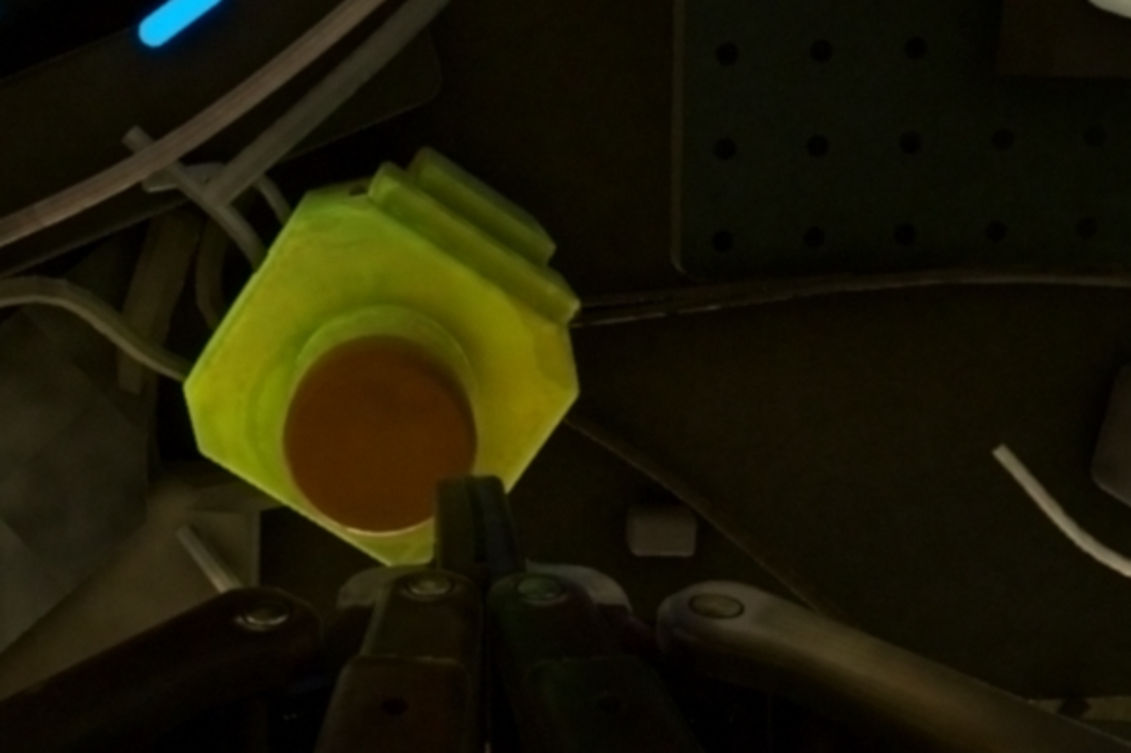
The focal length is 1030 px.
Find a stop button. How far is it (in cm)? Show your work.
Location: (405, 311)
Endpoints: (299, 511), (504, 197)
Apparent size = √((504 − 299)² + (511 − 197)²) = 375 px
Real size ≈ 8.7 cm
Depth = focal length × real size / apparent size = 1030 × 8.7 / 375 = 23.9 cm
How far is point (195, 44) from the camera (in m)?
0.241
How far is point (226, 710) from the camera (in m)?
0.107
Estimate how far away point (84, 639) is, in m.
0.294
